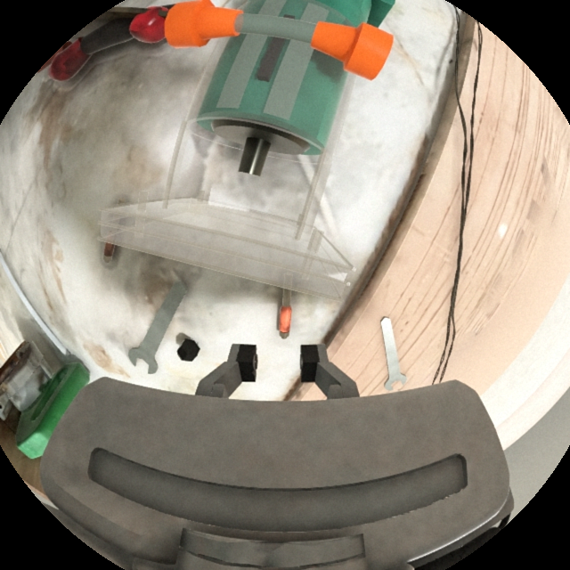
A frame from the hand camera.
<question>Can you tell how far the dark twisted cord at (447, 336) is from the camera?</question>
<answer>0.169 m.</answer>
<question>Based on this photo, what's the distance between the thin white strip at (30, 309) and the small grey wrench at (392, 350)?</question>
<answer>My estimate is 0.493 m.</answer>
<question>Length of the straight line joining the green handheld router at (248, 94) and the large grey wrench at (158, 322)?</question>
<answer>0.194 m</answer>
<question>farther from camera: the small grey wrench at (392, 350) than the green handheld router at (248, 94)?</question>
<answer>Yes</answer>
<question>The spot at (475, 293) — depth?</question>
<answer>The camera is 0.153 m from the spot at (475, 293).</answer>
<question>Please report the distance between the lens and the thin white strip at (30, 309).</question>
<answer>0.188 m, roughly.</answer>
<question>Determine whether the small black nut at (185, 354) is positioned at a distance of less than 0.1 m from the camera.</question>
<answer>No</answer>
